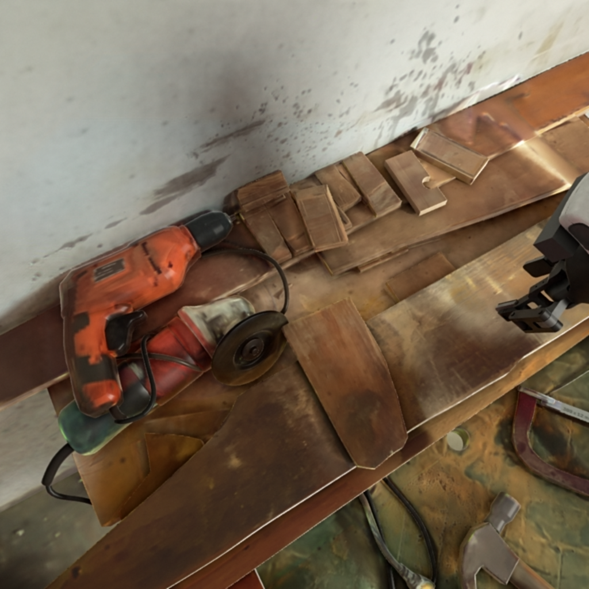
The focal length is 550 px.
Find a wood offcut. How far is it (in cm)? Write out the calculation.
Location: (457, 153)
Edges: (415, 139), (480, 171)
Size in pixels = √((480 - 415)² + (171 - 139)²) = 72 px
Real size ≈ 10.5 cm
Depth = focal length · real size / size in pixels = 550 · 10.5 / 72 = 80.2 cm
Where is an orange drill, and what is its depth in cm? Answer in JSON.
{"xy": [95, 325], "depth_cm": 63.8}
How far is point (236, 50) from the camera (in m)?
0.53
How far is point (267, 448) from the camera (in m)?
0.63
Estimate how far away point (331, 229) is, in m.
0.72
